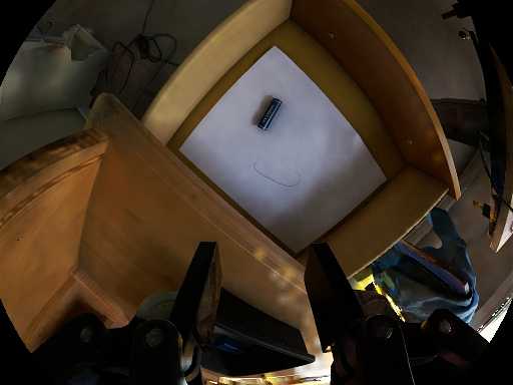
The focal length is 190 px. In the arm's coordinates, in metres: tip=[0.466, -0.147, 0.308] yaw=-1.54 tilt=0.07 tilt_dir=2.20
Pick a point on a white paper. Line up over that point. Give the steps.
White paper: pixel (317, 184)
Going straight down, the gripper lands at: (267, 154)
Gap right in the picture ≈ 0.080 m
Gap up in the picture ≈ -0.045 m
Picture right, in the arm's axes = (cos(yaw), sin(yaw)) = (cos(-1.54), sin(-1.54)) = (0.031, -1.000)
Picture up, in the arm's axes = (-sin(yaw), cos(yaw)) = (1.000, 0.031)
Move = gap right * picture right + gap up * picture up = 0.080 * (0.031, -1.000) + (-0.045) * (1.000, 0.031) = (-0.043, -0.081) m
New position = tip + move = (0.466, -0.147) + (-0.043, -0.081) = (0.423, -0.228) m
Distance to move = sqrt((-0.043)^2 + (-0.081)^2) = 0.092 m
Lined up before moving (within 0.02 m)? 0.092 >= 0.02, so no
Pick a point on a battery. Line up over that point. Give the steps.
Battery: pixel (268, 116)
Going straight down, the gripper lands at: (267, 154)
Gap right in the picture ≈ 0.001 m
Gap up in the picture ≈ 0.056 m
Picture right, in the arm's axes = (cos(yaw), sin(yaw)) = (cos(-1.54), sin(-1.54)) = (0.031, -1.000)
Picture up, in the arm's axes = (-sin(yaw), cos(yaw)) = (1.000, 0.031)
Move = gap right * picture right + gap up * picture up = 0.001 * (0.031, -1.000) + 0.056 * (1.000, 0.031) = (0.056, 0.001) m
New position = tip + move = (0.466, -0.147) + (0.056, 0.001) = (0.522, -0.146) m
Distance to move = sqrt(0.056^2 + 0.001^2) = 0.056 m
Lined up before moving (within 0.02 m)? 0.056 >= 0.02, so no
